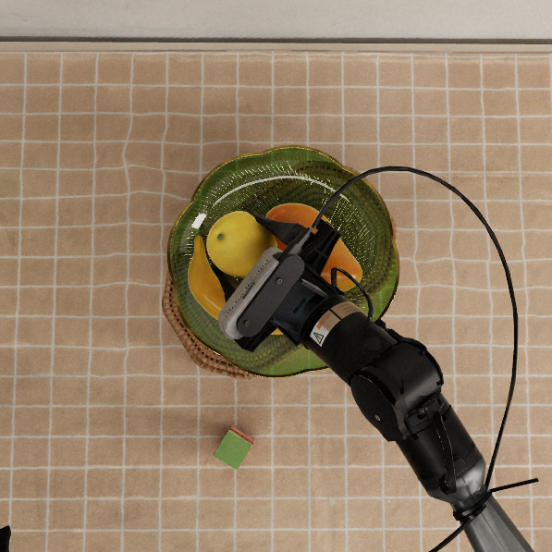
In the depth comparison of the surface at (9, 464) and the surface at (269, 281), the closer one is the surface at (269, 281).
The 3D distance between the surface at (9, 464) and the green box located at (232, 449) comes to 11.7 in.
The camera is separated from the green box located at (232, 449) by 34.8 in.
From the viewpoint of this photo, the surface at (74, 171) is 39.1 in away.
The depth at the surface at (146, 92) is 39.5 in.
Measured in 3D, the distance from the surface at (149, 48) to the surface at (304, 551) is 27.5 in.
From the viewpoint of this photo, the surface at (149, 48) is 40.0 in away.
From where the picture was taken, the surface at (342, 391) is about 37.7 in away.
